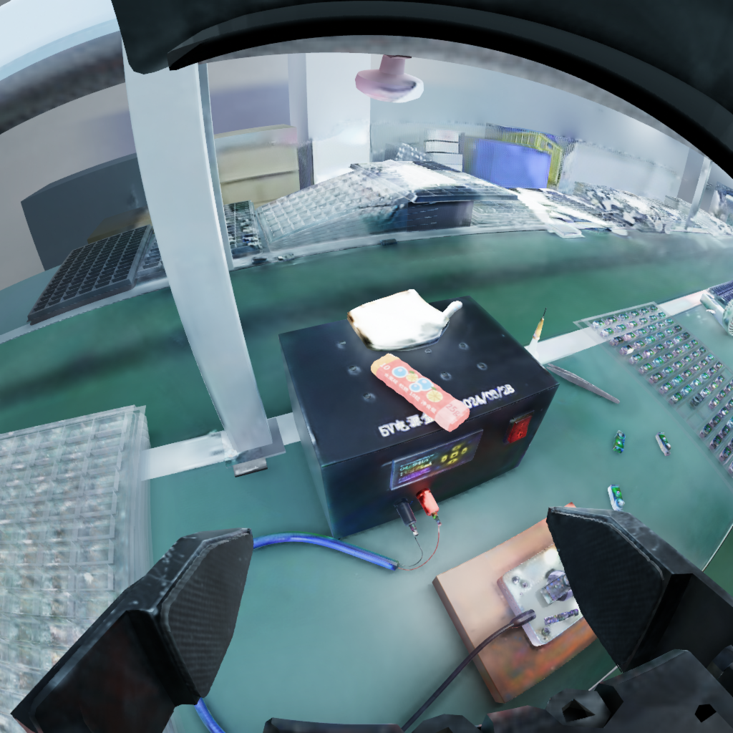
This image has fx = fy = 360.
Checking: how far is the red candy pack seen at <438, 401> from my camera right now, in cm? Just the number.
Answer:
24
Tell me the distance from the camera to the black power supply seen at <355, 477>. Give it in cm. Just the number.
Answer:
24
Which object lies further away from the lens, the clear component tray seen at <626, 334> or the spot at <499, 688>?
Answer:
clear component tray seen at <626, 334>
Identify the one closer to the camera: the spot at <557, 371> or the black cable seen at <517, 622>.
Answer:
black cable seen at <517, 622>
